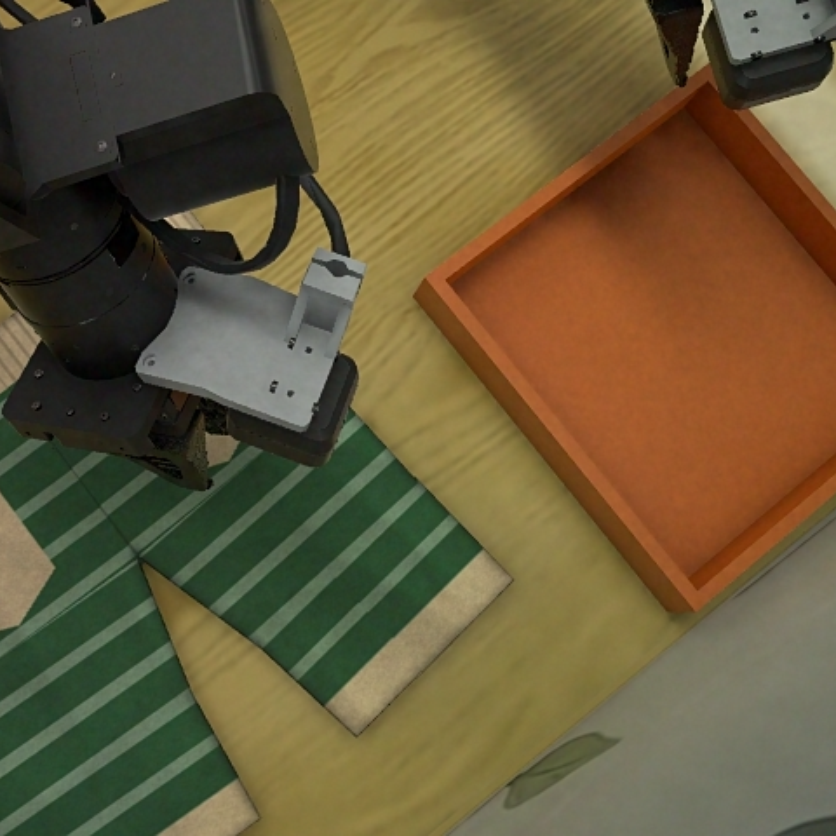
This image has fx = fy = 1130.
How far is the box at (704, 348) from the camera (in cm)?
61.3
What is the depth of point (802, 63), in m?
0.446
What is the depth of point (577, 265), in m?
0.659
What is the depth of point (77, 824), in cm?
58.9
